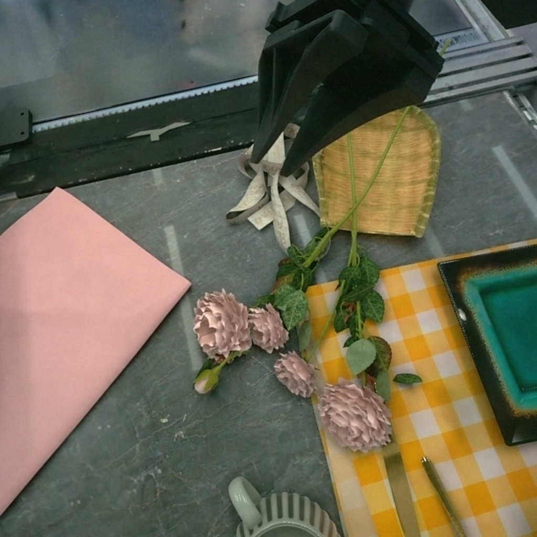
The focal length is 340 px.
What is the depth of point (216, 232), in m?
0.474
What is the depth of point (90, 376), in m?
0.402
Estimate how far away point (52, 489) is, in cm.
37.3
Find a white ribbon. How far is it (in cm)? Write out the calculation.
Pixel: (257, 215)
Endpoints: (237, 159), (314, 203)
Span in the image = sqrt((314 - 237)**2 + (203 - 159)**2) = 89 px
True span ~ 13.1 cm
Depth = focal length * true span / span in the image = 340 * 13.1 / 89 = 50.0 cm
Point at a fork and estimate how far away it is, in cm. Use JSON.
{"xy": [442, 494], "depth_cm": 35.0}
